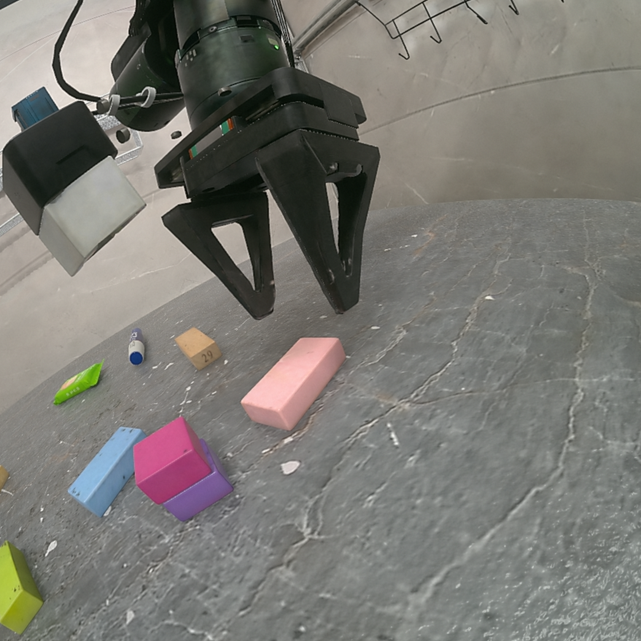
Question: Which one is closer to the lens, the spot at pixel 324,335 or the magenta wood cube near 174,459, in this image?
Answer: the magenta wood cube near 174,459

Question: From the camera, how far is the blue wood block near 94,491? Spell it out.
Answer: twelve centimetres

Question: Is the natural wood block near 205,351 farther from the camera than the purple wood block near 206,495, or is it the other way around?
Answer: the natural wood block

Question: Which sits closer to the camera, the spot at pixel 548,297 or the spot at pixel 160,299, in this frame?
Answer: the spot at pixel 548,297

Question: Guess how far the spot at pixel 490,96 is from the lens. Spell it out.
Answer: thirty-seven centimetres

